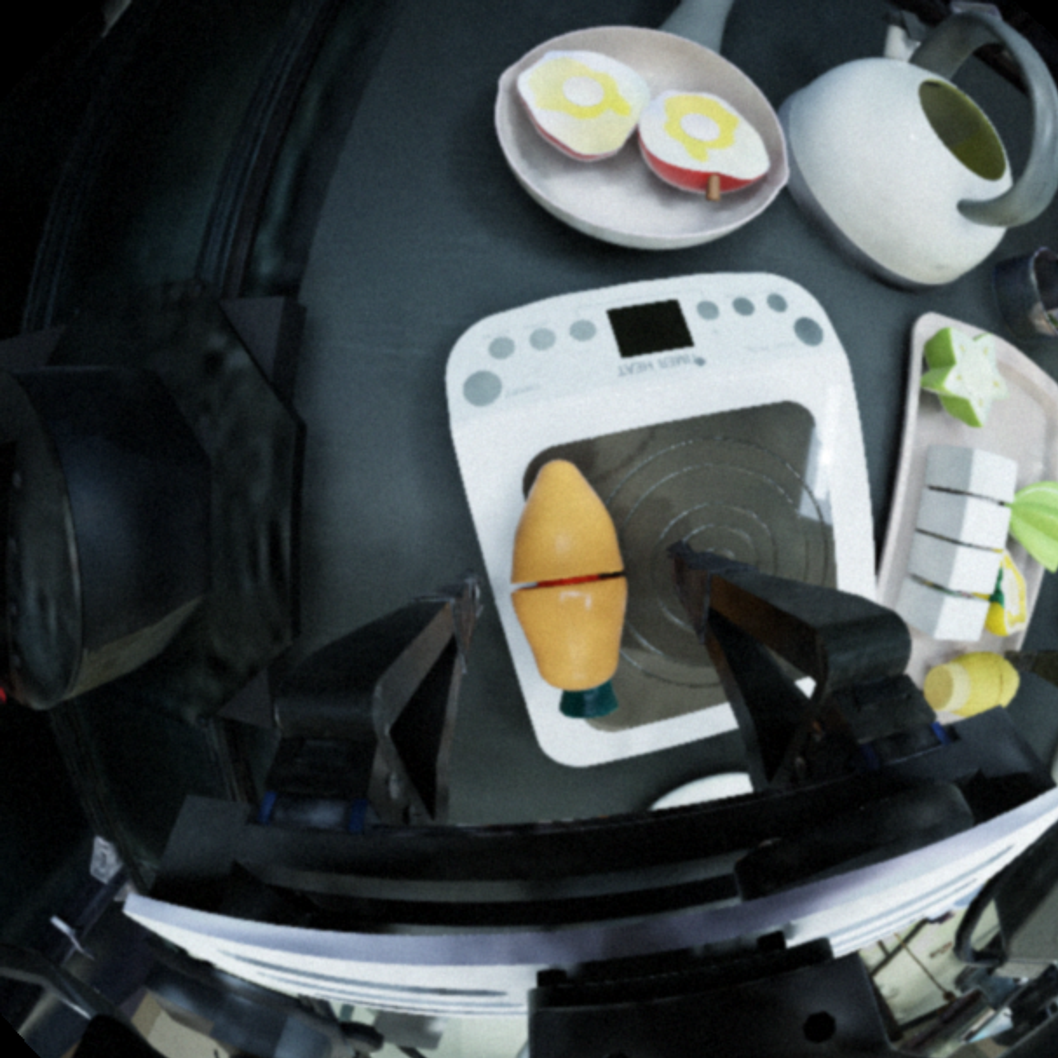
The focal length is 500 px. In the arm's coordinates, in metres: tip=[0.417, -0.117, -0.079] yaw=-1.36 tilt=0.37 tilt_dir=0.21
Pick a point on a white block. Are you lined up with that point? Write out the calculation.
White block: at (956, 518)
Going straight down, the gripper lands at: (572, 556)
Gap right in the picture: about 0.178 m
Gap up in the picture: about 0.003 m
Picture right, in the arm's axes = (cos(yaw), sin(yaw)) = (cos(-1.36), sin(-1.36)) = (0.209, -0.978)
Picture up, in the arm's axes = (-sin(yaw), cos(yaw)) = (0.978, 0.209)
Move = gap right * picture right + gap up * picture up = 0.178 * (0.209, -0.978) + 0.003 * (0.978, 0.209) = (0.040, -0.173) m
Target = tip + move = (0.417, -0.117) + (0.040, -0.173) = (0.457, -0.290) m
Distance to move = sqrt(0.040^2 + (-0.173)^2) = 0.178 m
Lined up (within 0.02 m)? 0.178 >= 0.02, so no
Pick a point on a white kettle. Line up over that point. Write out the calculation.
White kettle: at (854, 171)
Going straight down, the gripper lands at: (572, 556)
Gap right in the picture: about 0.129 m
Gap up in the picture: about 0.152 m
Picture right, in the arm's axes = (cos(yaw), sin(yaw)) = (cos(-1.36), sin(-1.36)) = (0.209, -0.978)
Picture up, in the arm's axes = (-sin(yaw), cos(yaw)) = (0.978, 0.209)
Move = gap right * picture right + gap up * picture up = 0.129 * (0.209, -0.978) + 0.152 * (0.978, 0.209) = (0.176, -0.094) m
Target = tip + move = (0.417, -0.117) + (0.176, -0.094) = (0.593, -0.211) m
Distance to move = sqrt(0.176^2 + (-0.094)^2) = 0.200 m
Lined up already (within 0.02 m)? 0.200 >= 0.02, so no
